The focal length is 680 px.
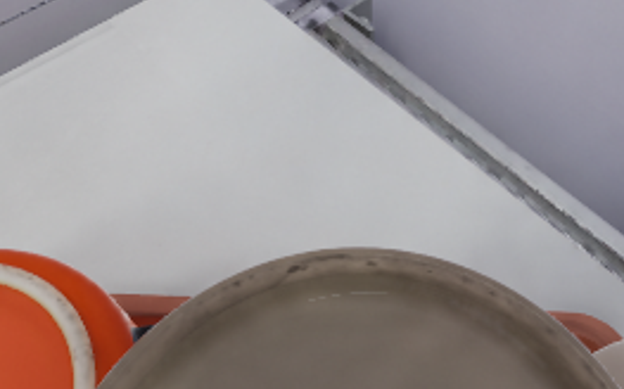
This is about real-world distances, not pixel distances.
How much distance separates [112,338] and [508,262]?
16.7cm

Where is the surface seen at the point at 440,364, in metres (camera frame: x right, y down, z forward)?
(0.018, 0.023, 0.091)

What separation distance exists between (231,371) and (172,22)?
0.294 meters

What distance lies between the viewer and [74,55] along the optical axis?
0.348 m

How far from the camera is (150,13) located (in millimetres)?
362

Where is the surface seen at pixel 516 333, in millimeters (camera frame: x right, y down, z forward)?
(28, 19, 91)

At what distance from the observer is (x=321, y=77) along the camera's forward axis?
1.082 ft

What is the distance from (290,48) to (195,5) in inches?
2.38

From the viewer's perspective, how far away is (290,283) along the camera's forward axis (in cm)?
9.7

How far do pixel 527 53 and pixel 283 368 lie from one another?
274mm

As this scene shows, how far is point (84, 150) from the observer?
315 millimetres

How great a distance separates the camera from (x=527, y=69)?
33.2 cm

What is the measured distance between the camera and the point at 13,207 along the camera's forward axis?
300 mm

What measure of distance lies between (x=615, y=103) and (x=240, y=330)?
0.257 m

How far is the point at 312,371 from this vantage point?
9.2 centimetres

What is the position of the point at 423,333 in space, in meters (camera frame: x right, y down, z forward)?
(0.016, 0.019, 0.093)

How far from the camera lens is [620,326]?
24.9 cm
